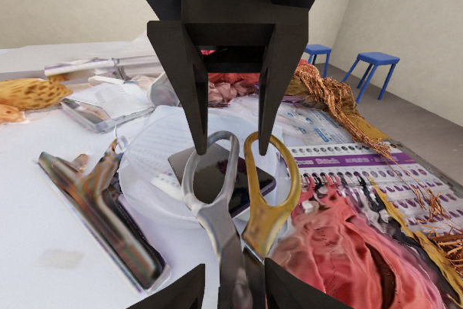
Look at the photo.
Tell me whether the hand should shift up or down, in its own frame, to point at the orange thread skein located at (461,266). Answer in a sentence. In the gripper's own frame, the vertical direction toward the orange thread skein located at (461,266) is down.
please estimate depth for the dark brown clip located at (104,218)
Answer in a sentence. The dark brown clip located at (104,218) lies at roughly 7.1 inches from the camera.
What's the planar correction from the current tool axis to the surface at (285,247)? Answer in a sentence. The sideways and vertical offset from the gripper's axis to the surface at (285,247) is 2.1 inches to the right and 1.5 inches down.
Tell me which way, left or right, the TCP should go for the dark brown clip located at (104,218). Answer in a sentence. The lateral correction needed for the dark brown clip located at (104,218) is to the left.
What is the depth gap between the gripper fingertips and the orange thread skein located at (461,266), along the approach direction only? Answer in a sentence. The forward distance from the fingertips along the approach axis to the orange thread skein located at (461,266) is 2.1 inches.
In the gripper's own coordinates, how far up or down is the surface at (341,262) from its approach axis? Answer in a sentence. For the arm to point straight at the surface at (341,262), its up/down shift in the gripper frame is 1.3 inches down.
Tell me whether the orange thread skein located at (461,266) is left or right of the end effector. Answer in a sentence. Compared with the jaws, the orange thread skein located at (461,266) is off to the right.
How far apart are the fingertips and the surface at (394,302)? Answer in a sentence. Right now, the surface at (394,302) is 5.4 inches from the gripper tips.
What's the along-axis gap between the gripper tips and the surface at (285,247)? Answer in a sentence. Measured along the approach axis, the fingertips are short of the surface at (285,247) by 3.5 inches.
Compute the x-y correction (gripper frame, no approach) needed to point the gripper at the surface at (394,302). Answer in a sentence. In the gripper frame, pointing the fingers straight at the surface at (394,302) calls for a shift of 4.8 inches to the right and 1.9 inches down.
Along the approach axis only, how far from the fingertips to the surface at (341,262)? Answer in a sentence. Depth-wise, along the approach, the surface at (341,262) lies in front of the fingers by 2.2 inches.
